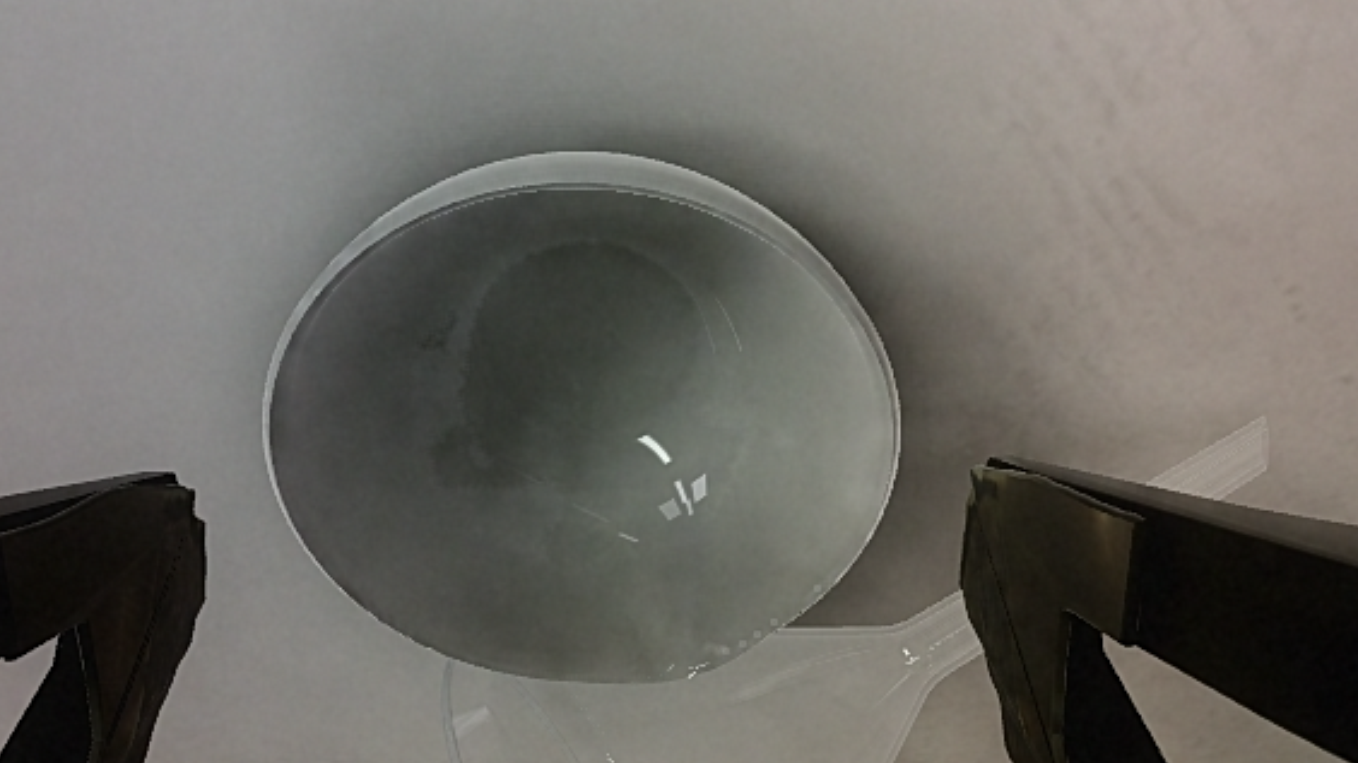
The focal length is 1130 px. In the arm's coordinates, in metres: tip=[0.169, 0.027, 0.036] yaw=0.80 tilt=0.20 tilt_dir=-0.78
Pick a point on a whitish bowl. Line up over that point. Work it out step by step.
Whitish bowl: pixel (437, 441)
Spot straight below the gripper: (590, 349)
Error right in the picture ≈ -0.019 m
Error up in the picture ≈ -0.010 m
Picture right, in the arm's axes = (cos(yaw), sin(yaw)) = (cos(0.80), sin(0.80)) = (0.697, 0.717)
Picture up, in the arm's axes = (-sin(yaw), cos(yaw)) = (-0.717, 0.697)
Move = error right * picture right + error up * picture up = -0.019 * (0.697, 0.717) + (-0.010) * (-0.717, 0.697) = (-0.006, -0.021) m
New position = tip + move = (0.169, 0.027) + (-0.006, -0.021) = (0.163, 0.006) m
Distance to move = sqrt((-0.006)^2 + (-0.021)^2) = 0.022 m
Lined up already (within 0.02 m)? 0.022 >= 0.02, so no
